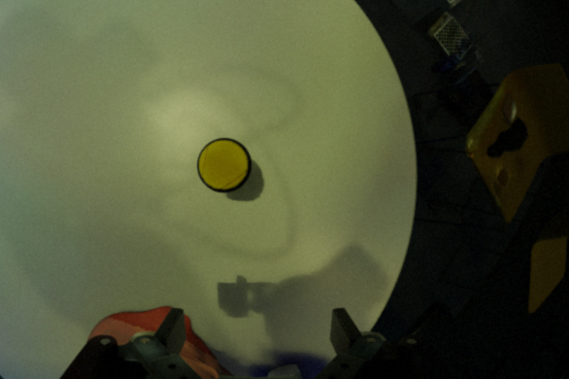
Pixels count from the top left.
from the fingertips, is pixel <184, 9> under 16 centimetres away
no
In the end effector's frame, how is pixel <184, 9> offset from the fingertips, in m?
0.096 metres left, then 0.307 metres up, then 0.165 metres forward
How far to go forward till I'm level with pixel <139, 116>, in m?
0.166 metres
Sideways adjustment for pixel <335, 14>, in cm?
10.5 centimetres right
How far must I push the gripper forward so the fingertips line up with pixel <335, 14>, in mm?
183 millimetres
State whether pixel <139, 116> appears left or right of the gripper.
left
